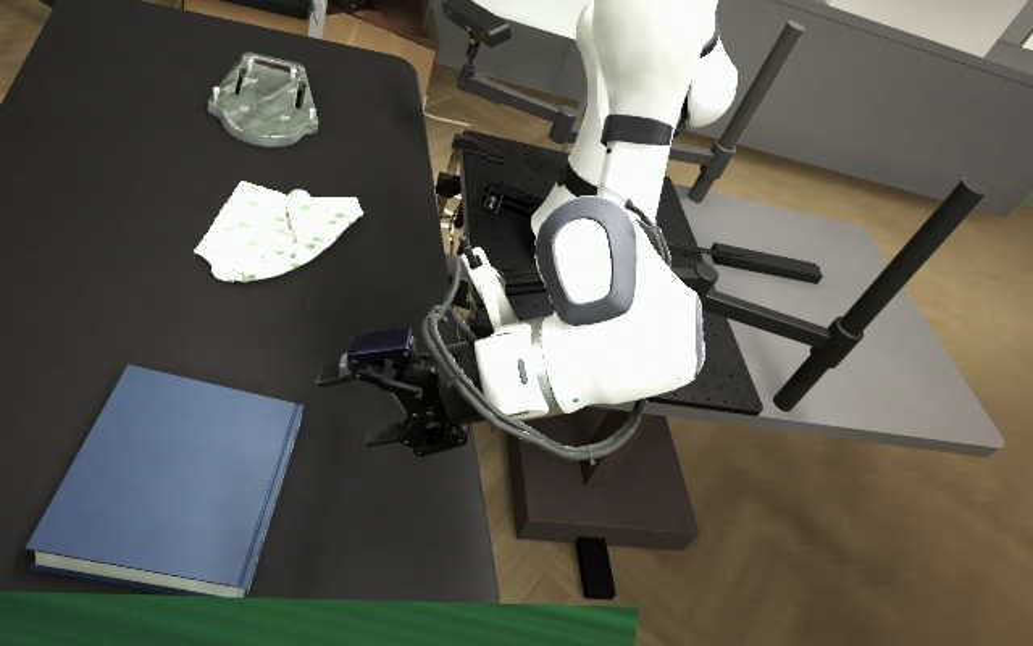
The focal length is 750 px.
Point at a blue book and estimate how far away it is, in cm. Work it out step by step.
Position in the image: (162, 488)
Edges: (138, 587), (187, 378)
Apparent span = sqrt((187 - 138)**2 + (587 - 378)**2) = 215 px
Physical span ~ 23.7 cm
Distance = focal length * physical span / apparent span = 750 * 23.7 / 215 = 82.7 cm
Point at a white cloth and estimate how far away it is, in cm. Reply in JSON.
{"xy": [267, 243], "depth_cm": 112.1}
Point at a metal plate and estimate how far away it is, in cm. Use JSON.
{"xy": [259, 94], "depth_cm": 137.7}
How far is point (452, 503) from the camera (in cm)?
92.8
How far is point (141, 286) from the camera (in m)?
1.010
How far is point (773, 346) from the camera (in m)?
1.356
